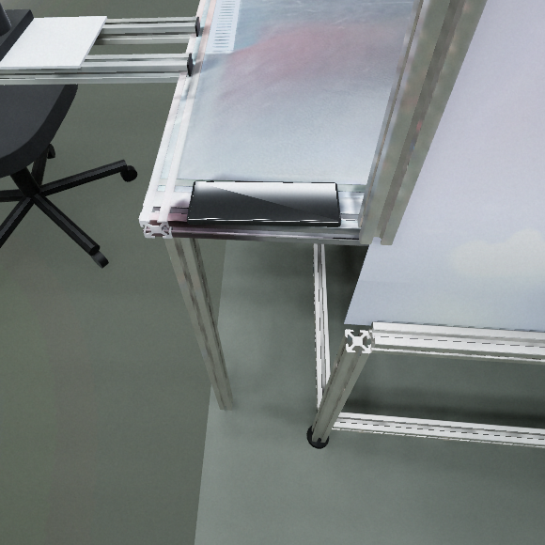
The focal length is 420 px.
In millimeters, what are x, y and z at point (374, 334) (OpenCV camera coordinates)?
(124, 70, 555)

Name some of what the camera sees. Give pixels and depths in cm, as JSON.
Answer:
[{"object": "black rectangular slab", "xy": [281, 212], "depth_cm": 41.1}]

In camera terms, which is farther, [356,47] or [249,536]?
[249,536]

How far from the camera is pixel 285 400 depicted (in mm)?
1095

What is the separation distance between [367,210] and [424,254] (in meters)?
0.10

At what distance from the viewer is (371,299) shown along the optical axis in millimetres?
522

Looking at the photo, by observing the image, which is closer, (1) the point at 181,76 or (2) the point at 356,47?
(1) the point at 181,76

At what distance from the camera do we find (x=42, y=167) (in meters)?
1.35

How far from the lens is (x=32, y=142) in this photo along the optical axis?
0.90 metres

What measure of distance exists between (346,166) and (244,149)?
0.12 meters

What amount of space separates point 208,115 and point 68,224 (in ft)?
2.97

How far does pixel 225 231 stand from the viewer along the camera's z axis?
0.44 metres

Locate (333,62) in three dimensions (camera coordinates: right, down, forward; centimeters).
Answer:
(8.6, -30.1, 56.4)

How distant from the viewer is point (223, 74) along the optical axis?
0.55 metres

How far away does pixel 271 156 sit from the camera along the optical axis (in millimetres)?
467

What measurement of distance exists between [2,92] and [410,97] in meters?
1.13

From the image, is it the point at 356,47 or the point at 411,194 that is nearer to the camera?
the point at 411,194

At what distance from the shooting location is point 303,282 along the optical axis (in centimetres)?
126.1
